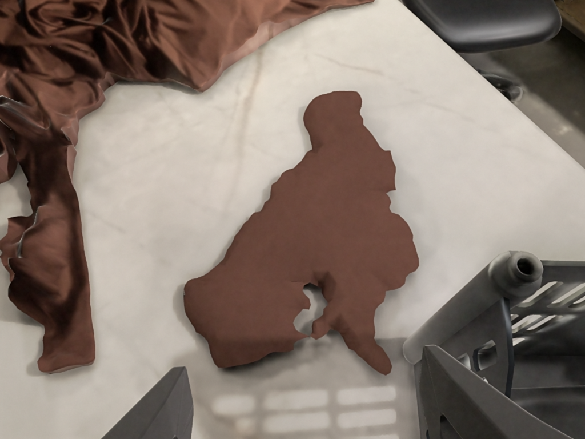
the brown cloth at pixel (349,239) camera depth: 0.371 m
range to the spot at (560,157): 0.444 m
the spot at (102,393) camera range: 0.341 m
